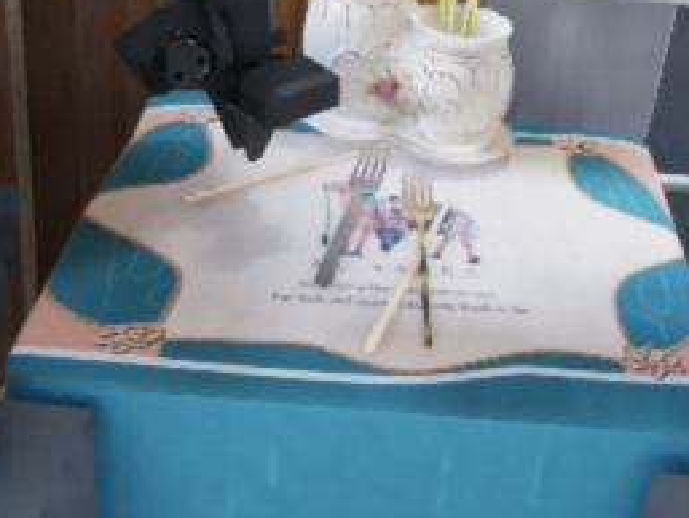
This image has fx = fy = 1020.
What's the camera's distance to the white ceramic utensil holder seen at (379, 28)? (Unit: cm) Around 82.3 centimetres.
Please tell me the depth of the point at (1, 259) as seen from the camera. (Unit: cm) Around 50.5 centimetres.
Which is the closer of the two, the point at (17, 487) or the point at (508, 92)? The point at (17, 487).
Is the point at (20, 479) out past 40 centimetres from the camera? True or false? True.
Can you tell how far the point at (355, 170) is from the camera? (Unit: cm) Around 84.4 centimetres.
I'd like to know the distance between the white ceramic utensil holder seen at (379, 28) and the point at (17, 487). (Unit: cm) Around 44.9 centimetres.
How far is the point at (285, 95) from me, looking through this camera? (Unit: cm) Around 67.4 centimetres.
From the camera, how far is the point at (76, 438)? (Unit: cm) Around 58.3 centimetres.
